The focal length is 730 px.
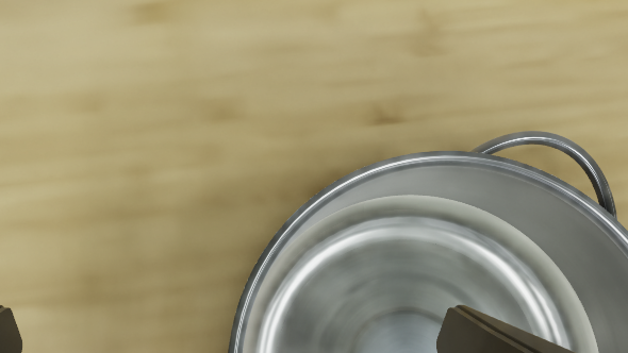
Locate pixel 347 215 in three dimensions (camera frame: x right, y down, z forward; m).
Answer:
(0.010, 0.013, 0.245)

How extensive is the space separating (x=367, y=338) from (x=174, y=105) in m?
0.10

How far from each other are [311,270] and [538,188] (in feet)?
0.25

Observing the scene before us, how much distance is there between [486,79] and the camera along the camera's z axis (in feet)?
0.89

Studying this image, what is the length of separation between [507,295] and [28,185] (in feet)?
0.55

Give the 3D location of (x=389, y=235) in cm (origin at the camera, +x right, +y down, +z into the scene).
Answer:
(2.5, 2.0, 25.1)

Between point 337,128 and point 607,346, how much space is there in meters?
0.11

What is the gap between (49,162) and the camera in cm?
24.3

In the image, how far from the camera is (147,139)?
249 millimetres

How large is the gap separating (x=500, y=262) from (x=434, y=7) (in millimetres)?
95

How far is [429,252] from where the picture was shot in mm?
252

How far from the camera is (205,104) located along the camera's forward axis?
0.836 feet

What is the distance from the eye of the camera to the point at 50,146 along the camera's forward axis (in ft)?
0.80

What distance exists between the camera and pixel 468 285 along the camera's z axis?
0.823 ft

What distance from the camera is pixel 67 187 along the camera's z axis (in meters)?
0.24

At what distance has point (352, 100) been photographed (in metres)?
0.26

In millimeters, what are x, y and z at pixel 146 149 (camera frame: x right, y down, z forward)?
(-59, -9, 248)
